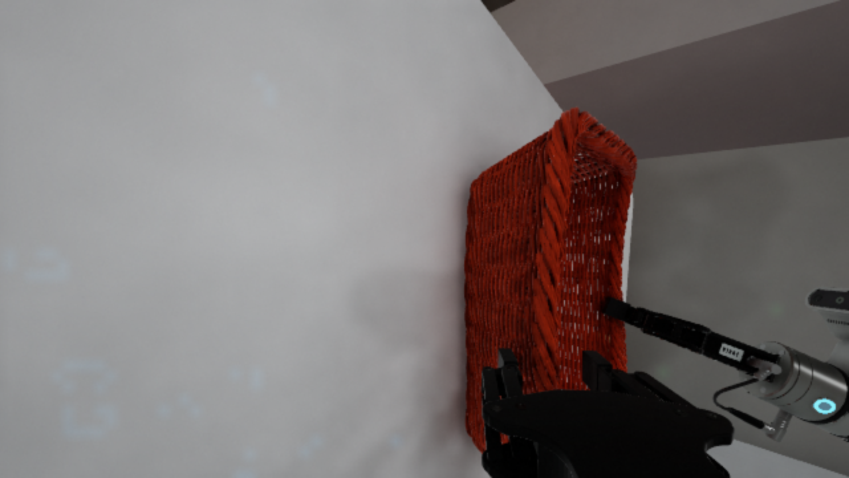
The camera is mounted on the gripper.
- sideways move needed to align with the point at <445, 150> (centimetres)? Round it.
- Best guess: 6 centimetres to the left.
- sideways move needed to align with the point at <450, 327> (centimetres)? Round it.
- Best guess: 6 centimetres to the left.
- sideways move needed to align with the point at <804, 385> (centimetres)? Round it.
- Best guess: 25 centimetres to the right.
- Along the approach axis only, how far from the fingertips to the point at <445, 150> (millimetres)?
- Approx. 50 millimetres.
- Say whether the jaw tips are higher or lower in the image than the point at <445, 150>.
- In the image, the jaw tips appear lower than the point at <445, 150>.
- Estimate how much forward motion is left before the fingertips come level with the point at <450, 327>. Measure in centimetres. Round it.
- Close to 6 centimetres.
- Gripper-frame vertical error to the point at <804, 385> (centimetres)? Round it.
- Shift 6 centimetres down.
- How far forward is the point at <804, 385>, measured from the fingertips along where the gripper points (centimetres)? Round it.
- 10 centimetres from the fingertips.
